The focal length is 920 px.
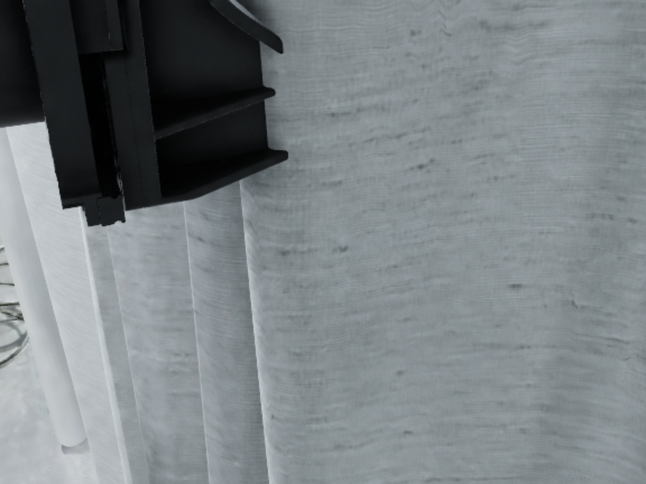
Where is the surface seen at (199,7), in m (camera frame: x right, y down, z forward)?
(-0.034, -0.065, 0.257)

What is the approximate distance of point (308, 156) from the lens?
292 mm

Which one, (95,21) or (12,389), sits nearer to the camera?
(95,21)

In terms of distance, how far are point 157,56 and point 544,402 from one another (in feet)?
0.681

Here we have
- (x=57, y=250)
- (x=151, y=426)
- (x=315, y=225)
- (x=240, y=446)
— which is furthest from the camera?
(x=57, y=250)

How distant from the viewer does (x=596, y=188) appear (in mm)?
312

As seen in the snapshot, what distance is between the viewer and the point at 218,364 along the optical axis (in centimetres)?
41.3

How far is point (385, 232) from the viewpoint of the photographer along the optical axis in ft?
1.034

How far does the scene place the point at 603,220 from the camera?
31.8 centimetres

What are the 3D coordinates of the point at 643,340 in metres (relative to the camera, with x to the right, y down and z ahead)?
(0.117, 0.036, 0.335)

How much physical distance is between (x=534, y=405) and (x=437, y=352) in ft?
0.162

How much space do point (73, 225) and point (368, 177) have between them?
107.3 centimetres

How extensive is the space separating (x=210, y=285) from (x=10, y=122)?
15.0 centimetres

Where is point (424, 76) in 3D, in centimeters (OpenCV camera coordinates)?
(3.1, -5.1, 28.4)

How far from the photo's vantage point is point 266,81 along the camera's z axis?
27.7 cm

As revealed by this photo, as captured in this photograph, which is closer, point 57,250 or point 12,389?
point 57,250

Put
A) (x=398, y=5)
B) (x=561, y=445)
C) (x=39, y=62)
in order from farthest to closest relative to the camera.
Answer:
1. (x=561, y=445)
2. (x=398, y=5)
3. (x=39, y=62)

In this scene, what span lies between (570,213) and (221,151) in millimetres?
123

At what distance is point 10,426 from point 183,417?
1.458 m

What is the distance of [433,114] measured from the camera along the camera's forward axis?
0.293 meters

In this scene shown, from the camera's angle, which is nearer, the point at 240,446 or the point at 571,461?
the point at 571,461

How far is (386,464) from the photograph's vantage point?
383mm

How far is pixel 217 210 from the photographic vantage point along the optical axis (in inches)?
14.26
